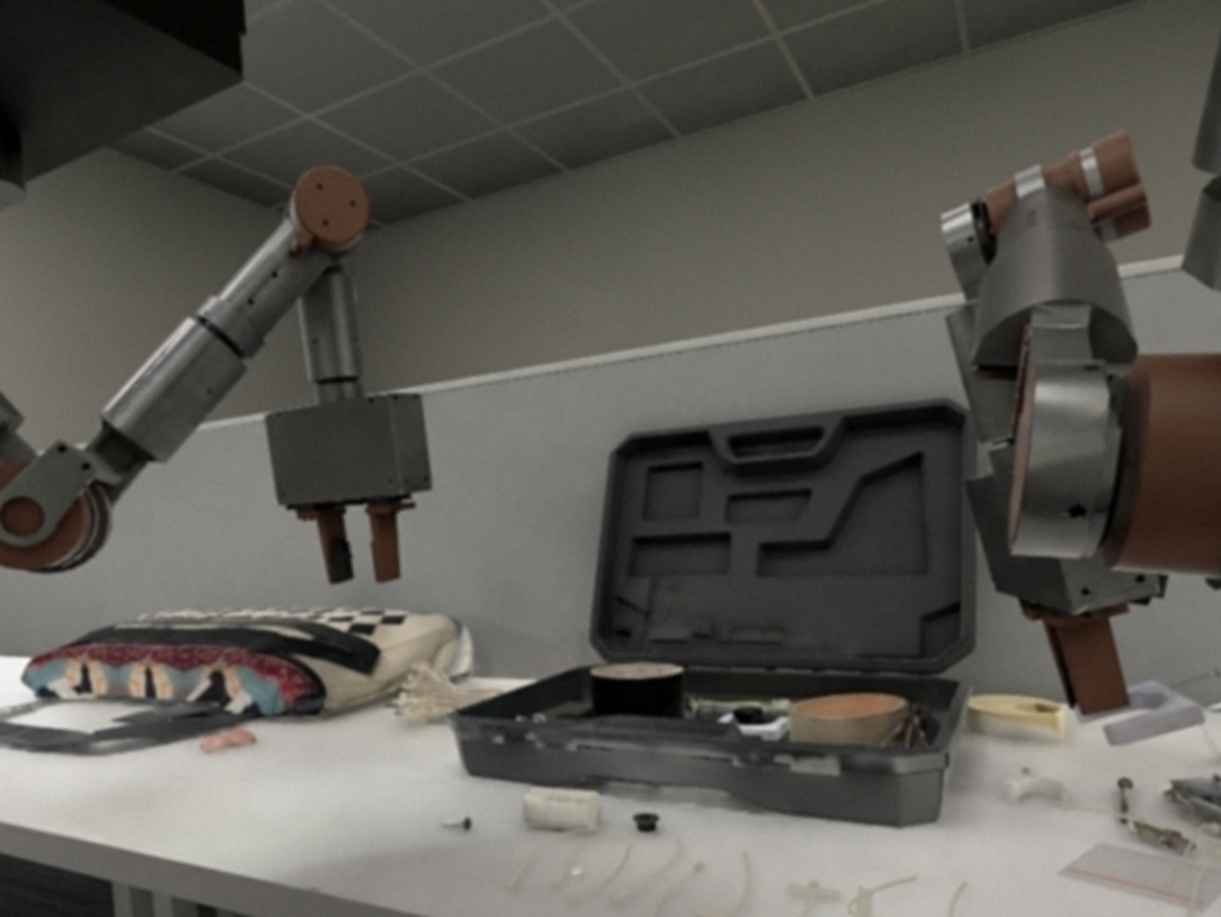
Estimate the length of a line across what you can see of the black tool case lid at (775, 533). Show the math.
Actual size ≈ 37.5 cm
Edge pixels: (601, 531), (977, 536)
Apparent size = √((977 − 601)² + (536 − 531)²) = 376 px
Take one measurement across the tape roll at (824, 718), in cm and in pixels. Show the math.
Actual size ≈ 8.4 cm
Edge pixels: (789, 719), (902, 719)
Apparent size = 902 − 789 = 113 px
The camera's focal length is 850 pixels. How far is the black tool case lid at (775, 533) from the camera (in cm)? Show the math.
Depth = focal length × actual size ÷ apparent size = 850 × 37.5 ÷ 376 = 84.8 cm
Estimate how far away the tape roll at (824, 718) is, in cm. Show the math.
Depth = focal length × actual size ÷ apparent size = 850 × 8.4 ÷ 113 = 63.2 cm
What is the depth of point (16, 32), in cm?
17.8
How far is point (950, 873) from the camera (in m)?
0.45
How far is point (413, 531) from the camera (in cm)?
118.4
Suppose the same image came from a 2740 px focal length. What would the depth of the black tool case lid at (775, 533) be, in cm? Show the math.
Depth = focal length × actual size ÷ apparent size = 2740 × 37.5 ÷ 376 = 273.3 cm
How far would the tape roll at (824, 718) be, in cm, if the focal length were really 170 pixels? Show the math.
Depth = focal length × actual size ÷ apparent size = 170 × 8.4 ÷ 113 = 12.6 cm
